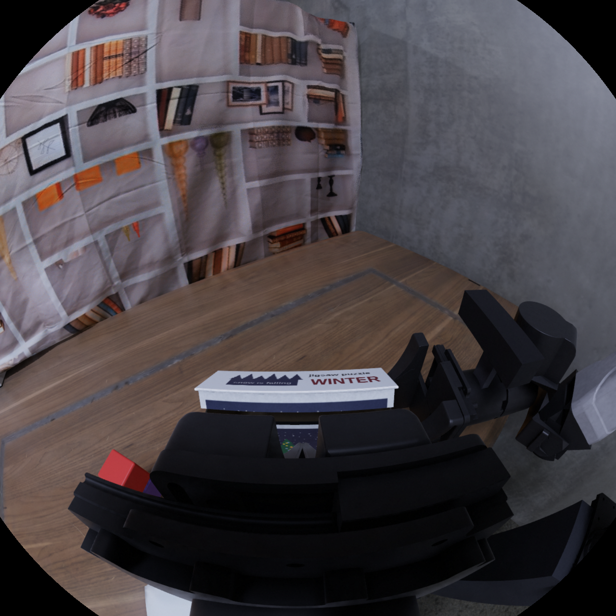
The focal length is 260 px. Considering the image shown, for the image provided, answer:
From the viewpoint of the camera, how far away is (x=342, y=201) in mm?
881

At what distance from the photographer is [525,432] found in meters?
0.161

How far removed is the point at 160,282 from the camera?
59.9cm

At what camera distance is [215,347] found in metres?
0.463

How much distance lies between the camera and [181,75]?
0.361 metres

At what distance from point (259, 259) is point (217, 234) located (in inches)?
6.19

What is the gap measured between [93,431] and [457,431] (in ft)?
1.653

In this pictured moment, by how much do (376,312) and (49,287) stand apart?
765mm

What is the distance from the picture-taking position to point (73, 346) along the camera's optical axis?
445 mm

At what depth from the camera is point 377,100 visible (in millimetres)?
655

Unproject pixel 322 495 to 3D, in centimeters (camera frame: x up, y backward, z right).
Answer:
(-3.1, -3.5, 0.2)

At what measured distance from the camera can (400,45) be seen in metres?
0.469

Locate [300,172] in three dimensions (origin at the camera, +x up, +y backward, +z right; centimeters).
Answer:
(41.7, -71.2, -2.4)

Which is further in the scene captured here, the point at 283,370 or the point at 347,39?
the point at 347,39

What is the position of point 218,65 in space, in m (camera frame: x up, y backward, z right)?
(0.582, -0.393, -0.214)

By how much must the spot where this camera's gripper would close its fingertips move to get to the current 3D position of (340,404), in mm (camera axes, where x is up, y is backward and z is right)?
(17, -32, 26)

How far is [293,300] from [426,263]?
0.452m

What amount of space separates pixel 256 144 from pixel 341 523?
740mm

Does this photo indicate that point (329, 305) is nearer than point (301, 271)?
Yes

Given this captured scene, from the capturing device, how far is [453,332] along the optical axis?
0.484m

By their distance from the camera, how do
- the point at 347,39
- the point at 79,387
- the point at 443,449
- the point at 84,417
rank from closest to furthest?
the point at 443,449
the point at 84,417
the point at 79,387
the point at 347,39

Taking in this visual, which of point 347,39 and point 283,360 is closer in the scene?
point 283,360

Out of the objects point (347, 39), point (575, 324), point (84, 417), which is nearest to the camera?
point (84, 417)

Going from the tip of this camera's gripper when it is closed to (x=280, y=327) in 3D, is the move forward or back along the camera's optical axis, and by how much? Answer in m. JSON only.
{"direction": "forward", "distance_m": 0.369}

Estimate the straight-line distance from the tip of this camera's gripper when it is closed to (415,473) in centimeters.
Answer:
12.7

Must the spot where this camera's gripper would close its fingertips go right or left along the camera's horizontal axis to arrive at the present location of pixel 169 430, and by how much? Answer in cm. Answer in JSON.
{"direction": "left", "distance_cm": 20.4}

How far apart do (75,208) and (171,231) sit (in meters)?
0.254
